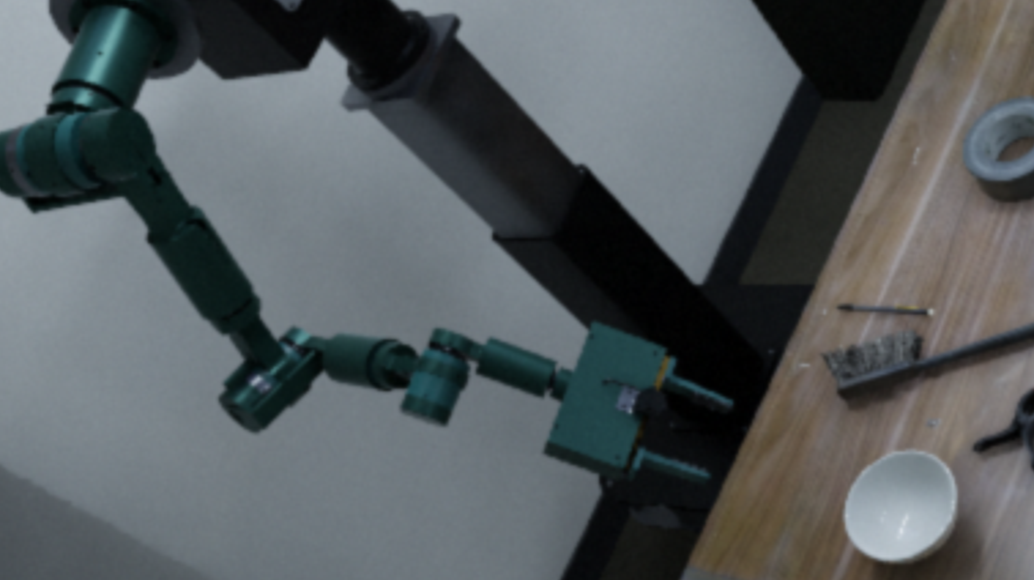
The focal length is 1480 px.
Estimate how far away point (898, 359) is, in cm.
188.2
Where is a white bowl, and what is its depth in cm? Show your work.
Pixel: (882, 510)
Endpoints: (901, 451), (901, 563)
Size in pixels = 563 − 451 = 112 px
Physical size ≈ 13.2 cm
Distance = focal length × physical size / size in pixels = 1480 × 13.2 / 112 = 174.4 cm
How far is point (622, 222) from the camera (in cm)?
233.1
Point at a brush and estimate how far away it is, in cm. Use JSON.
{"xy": [860, 376], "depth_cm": 188.8}
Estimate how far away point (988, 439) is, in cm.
176.3
